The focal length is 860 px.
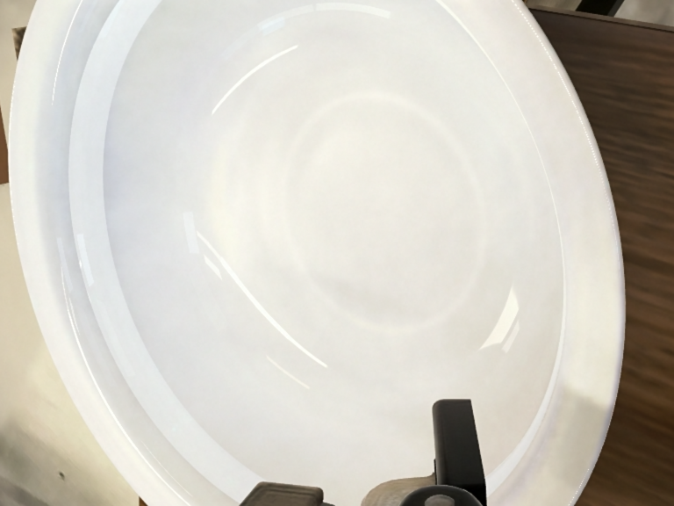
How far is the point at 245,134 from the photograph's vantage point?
1.009 ft

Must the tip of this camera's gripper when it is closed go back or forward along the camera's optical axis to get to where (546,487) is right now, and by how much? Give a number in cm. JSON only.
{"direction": "forward", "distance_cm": 3.2}

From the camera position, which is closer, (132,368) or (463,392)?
(463,392)

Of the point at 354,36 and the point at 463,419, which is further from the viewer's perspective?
the point at 354,36

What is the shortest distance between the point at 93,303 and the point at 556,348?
16.0cm

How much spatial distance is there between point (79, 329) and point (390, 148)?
0.405 feet

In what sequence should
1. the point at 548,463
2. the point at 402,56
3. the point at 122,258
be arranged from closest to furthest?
the point at 548,463 → the point at 402,56 → the point at 122,258

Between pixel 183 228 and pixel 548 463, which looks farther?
pixel 183 228

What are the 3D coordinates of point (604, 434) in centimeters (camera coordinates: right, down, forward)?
(5.8, 3.9, 18.3)

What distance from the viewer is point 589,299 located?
7.05 inches

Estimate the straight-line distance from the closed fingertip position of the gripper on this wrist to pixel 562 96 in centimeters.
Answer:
6.7

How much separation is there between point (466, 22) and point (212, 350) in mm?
174

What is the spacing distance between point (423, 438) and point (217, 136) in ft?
0.421

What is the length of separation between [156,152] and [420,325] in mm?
111

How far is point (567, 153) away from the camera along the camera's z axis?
17.3cm

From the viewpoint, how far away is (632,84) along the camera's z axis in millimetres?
231

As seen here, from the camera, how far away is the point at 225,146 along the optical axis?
31.1cm

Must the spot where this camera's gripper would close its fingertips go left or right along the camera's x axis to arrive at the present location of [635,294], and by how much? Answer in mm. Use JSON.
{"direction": "right", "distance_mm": 41}

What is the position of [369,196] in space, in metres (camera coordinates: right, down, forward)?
(0.011, -0.019, 0.288)

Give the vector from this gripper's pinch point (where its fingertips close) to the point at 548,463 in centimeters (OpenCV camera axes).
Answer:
(0.3, 1.3, 3.1)

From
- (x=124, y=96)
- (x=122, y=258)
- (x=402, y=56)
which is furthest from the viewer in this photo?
(x=122, y=258)

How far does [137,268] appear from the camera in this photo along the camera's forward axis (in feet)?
1.019

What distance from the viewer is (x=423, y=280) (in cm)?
28.3

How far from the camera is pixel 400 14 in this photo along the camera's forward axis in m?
0.253

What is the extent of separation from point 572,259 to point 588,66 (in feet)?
0.263

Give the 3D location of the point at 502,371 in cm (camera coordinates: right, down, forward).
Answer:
(5.1, 3.7, 26.3)

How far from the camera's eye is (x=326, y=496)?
27.6 cm
